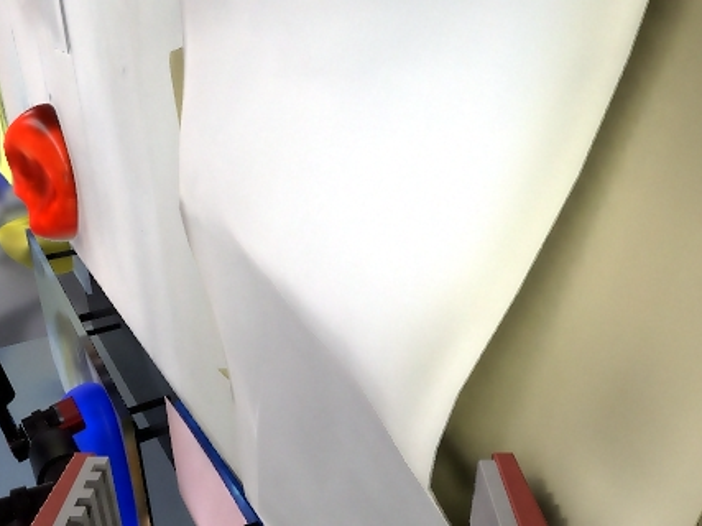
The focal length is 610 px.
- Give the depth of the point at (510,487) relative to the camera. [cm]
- Approximately 10.9 cm
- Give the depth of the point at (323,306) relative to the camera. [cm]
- Approximately 21.0 cm
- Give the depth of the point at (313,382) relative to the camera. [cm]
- Approximately 29.1 cm
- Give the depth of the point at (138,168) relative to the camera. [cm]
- Approximately 60.6 cm
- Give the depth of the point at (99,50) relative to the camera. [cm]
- Approximately 64.4 cm
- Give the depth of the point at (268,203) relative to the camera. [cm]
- Approximately 26.9 cm
